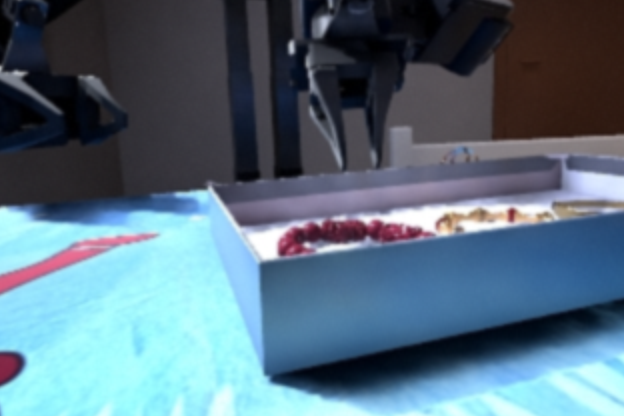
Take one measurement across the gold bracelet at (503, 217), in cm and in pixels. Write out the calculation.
Actual span ≈ 7.0 cm
Edge pixels: (436, 223), (551, 214)
Span in the image = sqrt((551 - 436)^2 + (223 - 214)^2) = 115 px
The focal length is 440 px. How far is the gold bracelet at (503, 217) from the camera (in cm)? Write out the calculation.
Distance = focal length * actual span / span in the image = 440 * 7.0 / 115 = 26.8 cm
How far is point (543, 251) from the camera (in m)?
0.15
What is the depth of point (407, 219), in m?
0.30
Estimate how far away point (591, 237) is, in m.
0.16
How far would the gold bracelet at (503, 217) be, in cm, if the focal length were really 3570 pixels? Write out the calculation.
Distance = focal length * actual span / span in the image = 3570 * 7.0 / 115 = 217.3 cm
